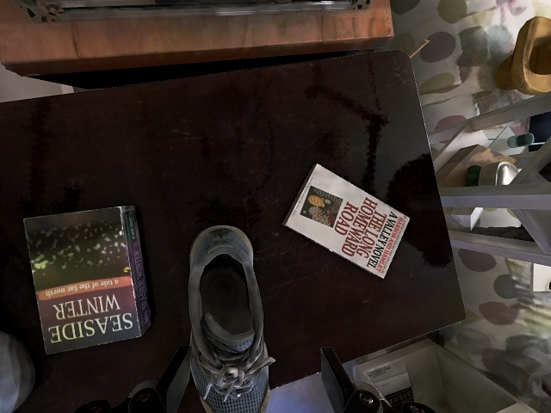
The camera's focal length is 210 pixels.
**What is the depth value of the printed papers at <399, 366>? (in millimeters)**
1151 millimeters.

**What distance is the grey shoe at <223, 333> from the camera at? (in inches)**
7.7 inches.

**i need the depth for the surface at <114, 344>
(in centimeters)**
26.4 centimeters.

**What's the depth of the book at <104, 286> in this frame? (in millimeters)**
237 millimeters.

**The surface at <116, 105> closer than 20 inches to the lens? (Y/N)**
Y.

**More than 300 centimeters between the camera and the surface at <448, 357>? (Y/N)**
N.

